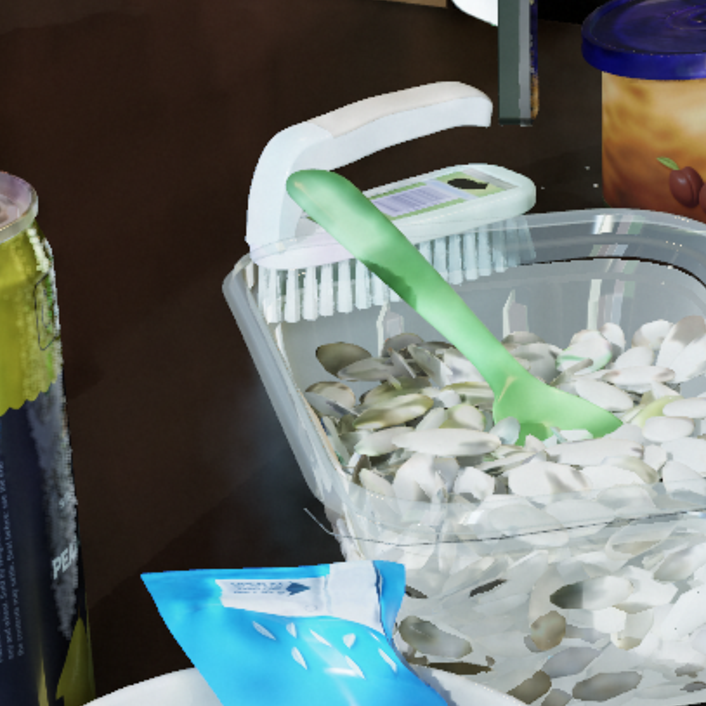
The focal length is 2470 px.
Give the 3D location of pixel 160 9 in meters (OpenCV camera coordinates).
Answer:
(-0.092, -0.165, 1.183)

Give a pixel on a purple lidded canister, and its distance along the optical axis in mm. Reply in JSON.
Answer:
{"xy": [660, 47], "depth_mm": 854}

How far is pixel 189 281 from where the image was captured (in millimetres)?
851

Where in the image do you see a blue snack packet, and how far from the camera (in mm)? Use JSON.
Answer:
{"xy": [311, 640], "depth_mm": 478}

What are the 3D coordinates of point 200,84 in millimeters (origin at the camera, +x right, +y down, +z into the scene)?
(-66, -116, 1067)

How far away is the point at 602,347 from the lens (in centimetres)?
68.6

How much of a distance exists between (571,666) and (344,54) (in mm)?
573

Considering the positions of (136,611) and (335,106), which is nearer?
(136,611)

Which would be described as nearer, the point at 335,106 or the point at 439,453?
the point at 439,453

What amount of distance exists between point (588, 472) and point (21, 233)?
0.158 metres

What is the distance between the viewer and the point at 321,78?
1.065 metres

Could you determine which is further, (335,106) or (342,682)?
(335,106)

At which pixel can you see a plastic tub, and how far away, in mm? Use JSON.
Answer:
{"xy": [510, 536], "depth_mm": 529}

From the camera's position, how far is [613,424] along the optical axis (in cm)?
63.3

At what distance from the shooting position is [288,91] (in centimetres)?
105.1

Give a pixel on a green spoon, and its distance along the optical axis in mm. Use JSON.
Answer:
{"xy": [309, 184], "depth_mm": 697}

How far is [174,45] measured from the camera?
1124mm

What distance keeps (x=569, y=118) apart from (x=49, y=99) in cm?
22.5

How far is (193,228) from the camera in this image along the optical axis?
0.901 m

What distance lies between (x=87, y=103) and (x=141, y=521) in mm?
399

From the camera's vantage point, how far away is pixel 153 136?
1003mm
